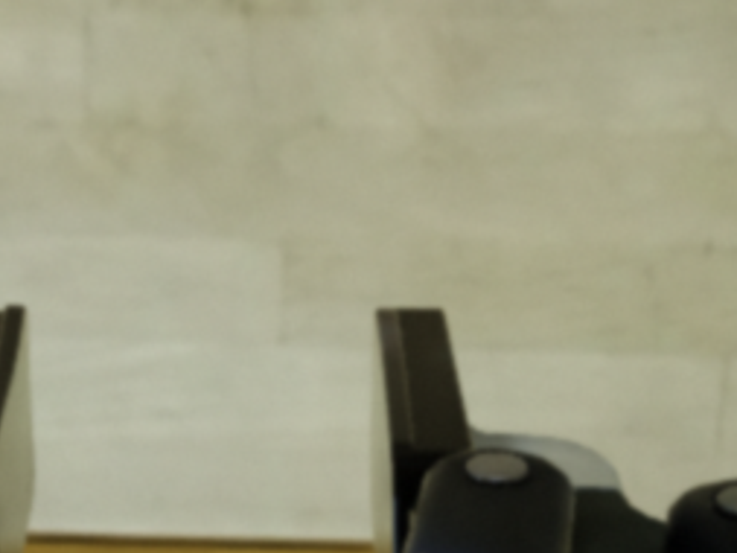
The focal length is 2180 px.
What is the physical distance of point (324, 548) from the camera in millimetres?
715

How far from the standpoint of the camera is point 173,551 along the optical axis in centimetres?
71.1

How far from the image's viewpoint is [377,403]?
207mm

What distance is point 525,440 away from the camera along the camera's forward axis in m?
0.190
